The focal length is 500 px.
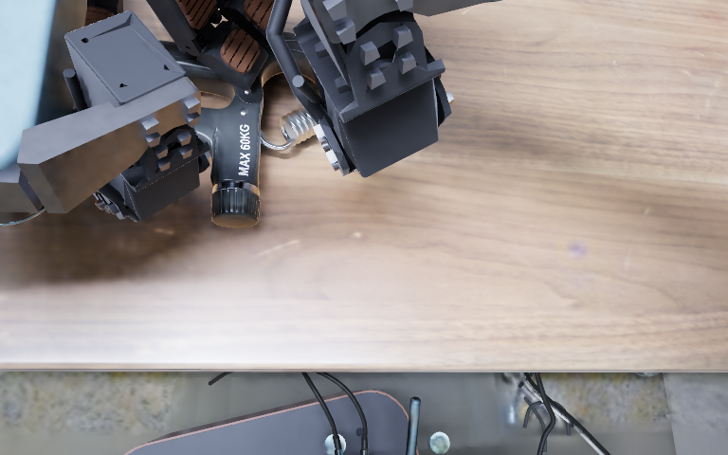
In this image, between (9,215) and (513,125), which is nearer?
(9,215)

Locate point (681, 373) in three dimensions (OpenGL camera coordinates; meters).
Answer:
(0.726, -0.335, -1.153)

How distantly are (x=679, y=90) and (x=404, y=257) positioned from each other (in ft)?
0.723

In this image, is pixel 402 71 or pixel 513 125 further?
pixel 513 125

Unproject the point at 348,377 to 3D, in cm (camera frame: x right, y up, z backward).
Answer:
(-3.3, -32.1, -107.6)

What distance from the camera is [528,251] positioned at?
0.268 meters

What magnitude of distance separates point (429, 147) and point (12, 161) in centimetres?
20.3

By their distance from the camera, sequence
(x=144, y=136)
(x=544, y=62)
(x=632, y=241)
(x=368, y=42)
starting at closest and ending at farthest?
(x=368, y=42), (x=144, y=136), (x=632, y=241), (x=544, y=62)

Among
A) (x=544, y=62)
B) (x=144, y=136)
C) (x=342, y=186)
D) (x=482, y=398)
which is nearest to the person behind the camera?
(x=144, y=136)

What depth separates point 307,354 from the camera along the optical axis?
23.1 centimetres

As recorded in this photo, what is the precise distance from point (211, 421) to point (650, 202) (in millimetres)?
940

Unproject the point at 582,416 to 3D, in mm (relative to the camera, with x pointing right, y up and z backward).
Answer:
(496, -430, -1144)

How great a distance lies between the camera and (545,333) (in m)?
0.255

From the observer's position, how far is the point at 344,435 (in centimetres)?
78.9

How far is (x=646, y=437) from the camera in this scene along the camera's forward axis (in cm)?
115.6

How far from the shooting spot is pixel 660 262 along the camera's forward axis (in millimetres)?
281

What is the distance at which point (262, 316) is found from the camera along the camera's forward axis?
0.762 feet

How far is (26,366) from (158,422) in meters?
0.880

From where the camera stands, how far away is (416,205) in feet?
0.866

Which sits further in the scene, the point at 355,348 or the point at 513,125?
the point at 513,125

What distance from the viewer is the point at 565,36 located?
0.320 metres

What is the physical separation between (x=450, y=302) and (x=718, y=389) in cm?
110.9

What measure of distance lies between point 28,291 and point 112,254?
0.036m
